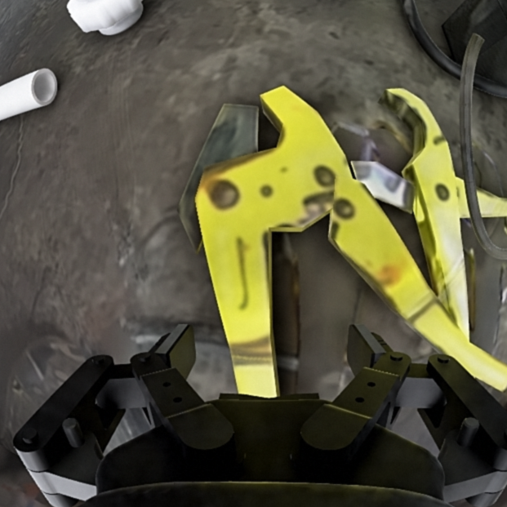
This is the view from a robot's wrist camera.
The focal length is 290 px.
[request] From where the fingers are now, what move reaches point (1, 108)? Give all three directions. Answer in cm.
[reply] left by 23.1 cm / up by 17.1 cm / forward by 2.2 cm
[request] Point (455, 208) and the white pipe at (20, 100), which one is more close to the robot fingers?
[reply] point (455, 208)
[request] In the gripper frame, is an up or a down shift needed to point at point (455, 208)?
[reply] up
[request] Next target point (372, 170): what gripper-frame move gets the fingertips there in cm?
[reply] right by 5.8 cm / up by 9.1 cm / forward by 1.8 cm
